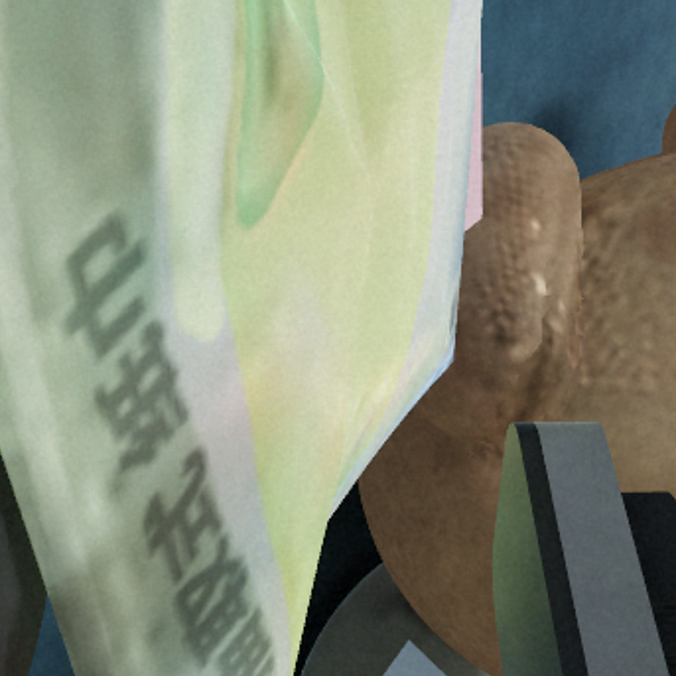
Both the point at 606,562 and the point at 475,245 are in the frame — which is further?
the point at 475,245

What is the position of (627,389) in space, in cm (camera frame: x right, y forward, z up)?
(5.1, 21.5, -0.9)

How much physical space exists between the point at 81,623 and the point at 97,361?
2.5 centimetres

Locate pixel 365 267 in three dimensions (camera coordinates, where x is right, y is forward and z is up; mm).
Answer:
(3, 130, 8)

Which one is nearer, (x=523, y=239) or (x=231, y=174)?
(x=231, y=174)

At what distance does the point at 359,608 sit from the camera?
304mm

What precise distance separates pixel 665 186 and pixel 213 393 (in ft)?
0.478

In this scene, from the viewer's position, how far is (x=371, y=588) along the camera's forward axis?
1.006ft

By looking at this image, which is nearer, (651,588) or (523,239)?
(651,588)

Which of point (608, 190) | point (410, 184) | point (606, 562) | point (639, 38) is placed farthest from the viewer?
point (639, 38)

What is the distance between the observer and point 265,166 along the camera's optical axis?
10.2 cm

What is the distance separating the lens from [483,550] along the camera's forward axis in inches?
8.70

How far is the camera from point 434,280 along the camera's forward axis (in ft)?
0.532

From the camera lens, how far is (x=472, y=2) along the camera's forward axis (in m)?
0.155

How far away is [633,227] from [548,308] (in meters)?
0.025

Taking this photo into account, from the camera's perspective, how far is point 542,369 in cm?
21.1

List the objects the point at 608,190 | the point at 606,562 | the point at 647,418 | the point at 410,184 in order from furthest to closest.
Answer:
the point at 608,190, the point at 647,418, the point at 410,184, the point at 606,562

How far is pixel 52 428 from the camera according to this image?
91 millimetres

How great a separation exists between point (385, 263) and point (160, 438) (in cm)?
4.2

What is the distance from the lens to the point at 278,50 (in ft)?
0.319

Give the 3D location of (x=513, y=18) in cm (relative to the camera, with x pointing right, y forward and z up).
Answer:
(3.8, 25.6, 6.8)

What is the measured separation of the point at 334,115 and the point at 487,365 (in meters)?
0.105

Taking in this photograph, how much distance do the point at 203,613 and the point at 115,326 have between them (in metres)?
0.037
